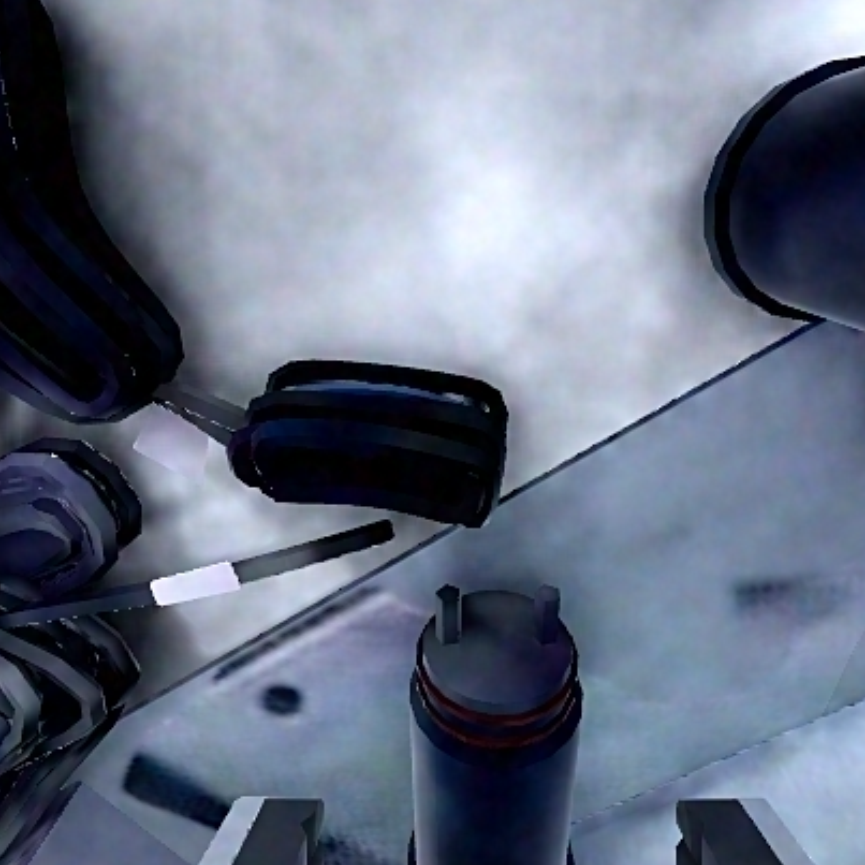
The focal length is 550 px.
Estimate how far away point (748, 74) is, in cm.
10.4
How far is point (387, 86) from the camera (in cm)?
10.5
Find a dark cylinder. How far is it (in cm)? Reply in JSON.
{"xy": [516, 855], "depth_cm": 12.0}
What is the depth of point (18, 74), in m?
0.090
